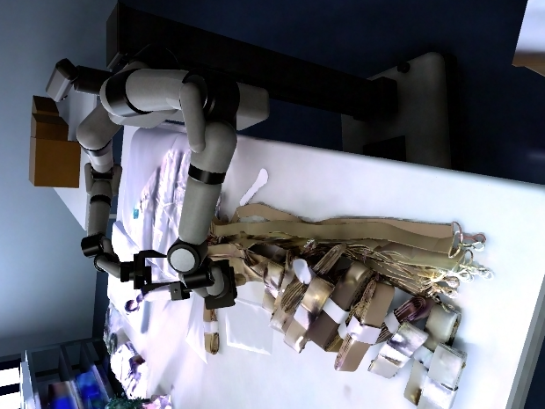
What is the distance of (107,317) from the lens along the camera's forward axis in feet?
8.098

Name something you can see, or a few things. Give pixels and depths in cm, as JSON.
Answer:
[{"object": "wrapped strap", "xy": [351, 289], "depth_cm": 78.2}, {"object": "beige strap", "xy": [378, 230], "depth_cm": 83.9}]

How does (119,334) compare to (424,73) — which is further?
(119,334)

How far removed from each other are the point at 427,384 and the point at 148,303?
152.3cm

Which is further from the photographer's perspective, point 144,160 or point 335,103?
point 144,160

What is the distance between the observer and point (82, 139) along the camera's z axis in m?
1.048

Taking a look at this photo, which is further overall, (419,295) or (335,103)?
(335,103)

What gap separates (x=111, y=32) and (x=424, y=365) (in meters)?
1.015

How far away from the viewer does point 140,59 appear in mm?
825

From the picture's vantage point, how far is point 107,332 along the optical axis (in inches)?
96.64

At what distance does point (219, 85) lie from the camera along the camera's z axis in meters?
0.630

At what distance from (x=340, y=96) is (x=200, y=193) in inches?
34.08

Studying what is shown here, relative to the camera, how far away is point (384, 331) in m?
0.790

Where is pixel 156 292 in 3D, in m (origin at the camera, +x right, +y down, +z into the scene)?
(-0.435, 0.331, 1.490)

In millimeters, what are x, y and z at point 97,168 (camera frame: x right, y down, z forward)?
(-559, -115, 1263)

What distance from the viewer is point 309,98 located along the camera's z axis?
1.320 meters

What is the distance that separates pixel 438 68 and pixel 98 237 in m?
1.266

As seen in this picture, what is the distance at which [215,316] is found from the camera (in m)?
1.420
